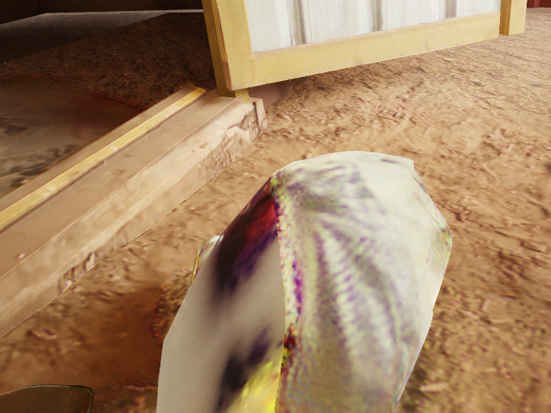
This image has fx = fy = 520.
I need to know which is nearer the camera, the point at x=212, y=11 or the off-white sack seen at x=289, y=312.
The off-white sack seen at x=289, y=312.
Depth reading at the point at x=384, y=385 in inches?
8.3 in.
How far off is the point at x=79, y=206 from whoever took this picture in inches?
31.5 in.
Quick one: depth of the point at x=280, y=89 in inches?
53.0 in.
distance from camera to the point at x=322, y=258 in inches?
9.6 in.
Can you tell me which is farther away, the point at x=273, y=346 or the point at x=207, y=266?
The point at x=207, y=266.
